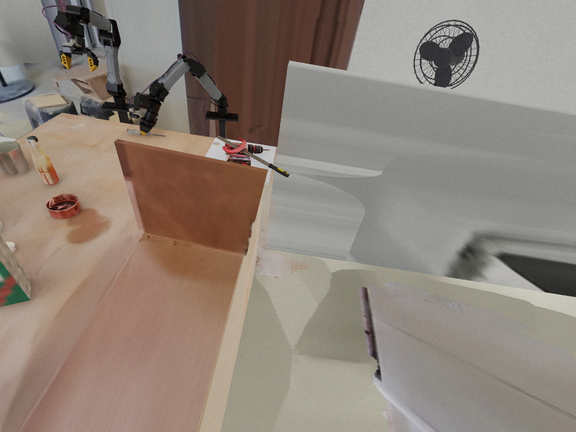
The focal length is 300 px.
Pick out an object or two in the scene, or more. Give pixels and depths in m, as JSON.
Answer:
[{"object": "grey metal cylinder", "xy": [16, 156], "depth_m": 1.234}, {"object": "bottle", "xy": [46, 162], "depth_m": 1.192}, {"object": "round red container", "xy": [55, 203], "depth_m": 1.163}]

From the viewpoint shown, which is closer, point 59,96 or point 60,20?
point 60,20

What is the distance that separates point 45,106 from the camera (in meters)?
2.32

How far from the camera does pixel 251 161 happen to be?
157.4 cm

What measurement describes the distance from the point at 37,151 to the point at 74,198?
0.22 m

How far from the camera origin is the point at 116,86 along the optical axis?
1.74m

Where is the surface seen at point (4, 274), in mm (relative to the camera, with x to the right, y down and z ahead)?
(-751, 156, 792)

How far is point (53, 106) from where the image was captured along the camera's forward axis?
2.34m

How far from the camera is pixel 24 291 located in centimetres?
85.6

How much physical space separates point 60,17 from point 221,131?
3.094ft

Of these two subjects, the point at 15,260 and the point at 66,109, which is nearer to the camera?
the point at 15,260

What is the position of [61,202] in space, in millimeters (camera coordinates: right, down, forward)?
(-889, -52, 1172)

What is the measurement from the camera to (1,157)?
120.4 centimetres

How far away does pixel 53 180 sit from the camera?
124.6 cm

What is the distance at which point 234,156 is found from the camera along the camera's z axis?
1430 mm

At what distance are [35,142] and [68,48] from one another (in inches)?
20.55

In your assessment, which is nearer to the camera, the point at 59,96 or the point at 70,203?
the point at 70,203

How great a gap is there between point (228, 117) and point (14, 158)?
1106mm
